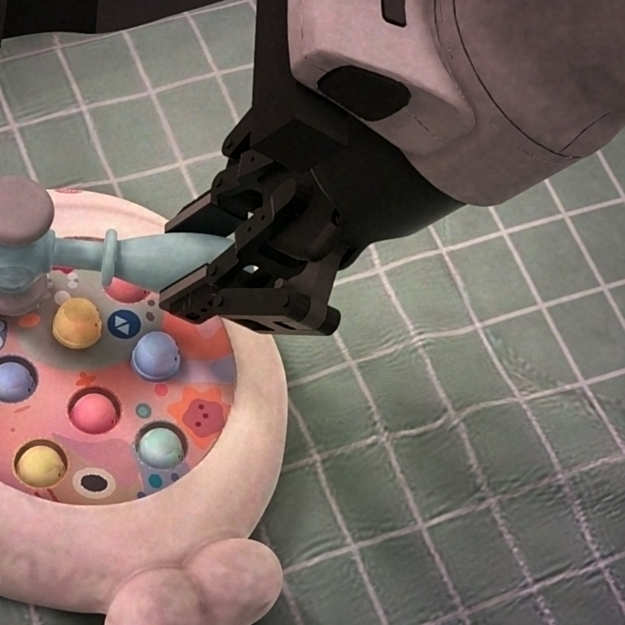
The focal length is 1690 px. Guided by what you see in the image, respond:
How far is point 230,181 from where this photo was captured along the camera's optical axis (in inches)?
29.32

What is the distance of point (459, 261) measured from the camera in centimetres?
90.3

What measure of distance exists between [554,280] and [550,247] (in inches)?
0.81

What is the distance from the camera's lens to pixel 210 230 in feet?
2.530

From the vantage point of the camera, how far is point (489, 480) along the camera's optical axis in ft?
2.746

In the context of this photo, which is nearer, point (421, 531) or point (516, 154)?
point (516, 154)

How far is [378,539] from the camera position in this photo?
0.813 metres

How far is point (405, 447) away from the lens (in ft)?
2.755

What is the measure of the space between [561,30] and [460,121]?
5.2 centimetres

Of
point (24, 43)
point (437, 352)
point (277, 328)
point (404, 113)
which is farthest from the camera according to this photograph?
point (24, 43)

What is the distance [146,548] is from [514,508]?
7.63 inches

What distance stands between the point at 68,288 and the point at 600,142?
29.1cm

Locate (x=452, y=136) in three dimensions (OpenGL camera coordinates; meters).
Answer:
(0.051, 0.064, -0.611)

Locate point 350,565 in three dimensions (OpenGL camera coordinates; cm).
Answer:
(1.8, -12.0, -80.2)

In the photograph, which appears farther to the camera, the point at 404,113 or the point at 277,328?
the point at 277,328

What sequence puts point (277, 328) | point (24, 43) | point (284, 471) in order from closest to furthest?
point (277, 328)
point (284, 471)
point (24, 43)

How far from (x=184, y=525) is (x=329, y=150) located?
0.718ft

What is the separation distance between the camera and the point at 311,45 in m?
0.589

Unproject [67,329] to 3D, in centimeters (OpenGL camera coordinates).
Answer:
(-11.3, -0.8, -77.8)

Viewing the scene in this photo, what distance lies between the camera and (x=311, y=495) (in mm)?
815

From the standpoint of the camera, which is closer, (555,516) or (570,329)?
(555,516)

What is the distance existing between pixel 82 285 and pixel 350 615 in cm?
20.1

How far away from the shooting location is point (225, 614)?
73.8 cm
